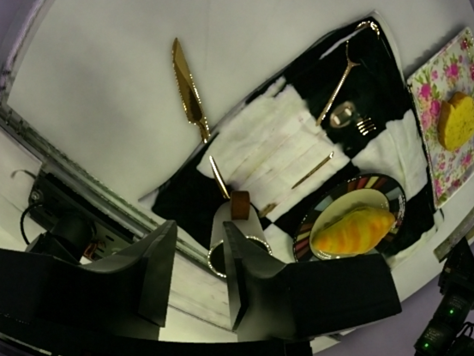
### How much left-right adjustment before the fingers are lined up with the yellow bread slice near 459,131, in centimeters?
right by 42.4 centimeters

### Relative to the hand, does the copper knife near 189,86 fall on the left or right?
left

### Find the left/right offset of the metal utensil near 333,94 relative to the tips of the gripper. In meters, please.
right by 0.157 meters

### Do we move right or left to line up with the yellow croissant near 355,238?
right

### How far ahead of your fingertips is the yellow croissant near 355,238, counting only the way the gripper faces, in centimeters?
roughly 6.7 centimeters

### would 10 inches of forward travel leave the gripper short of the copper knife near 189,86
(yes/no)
no

